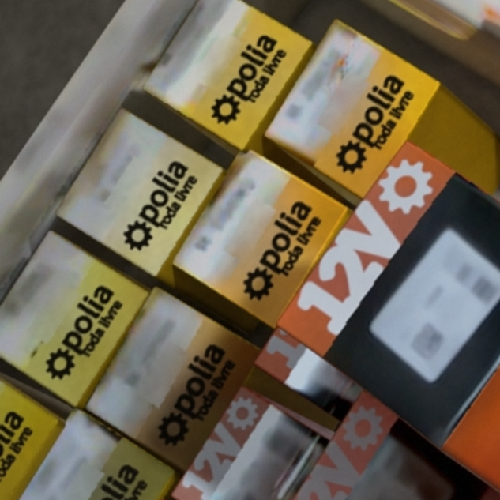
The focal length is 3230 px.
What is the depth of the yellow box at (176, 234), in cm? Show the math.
True size ≈ 4.8 cm
Opposite edges: (151, 275), (219, 166)
Size in pixels = √((219 - 151)² + (275 - 166)²) = 128 px
Distance from the camera = focal length × true size / size in pixels = 3230 × 4.8 / 128 = 121.1 cm
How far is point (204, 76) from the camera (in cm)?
122.8
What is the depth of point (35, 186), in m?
1.254
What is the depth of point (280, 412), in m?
1.176
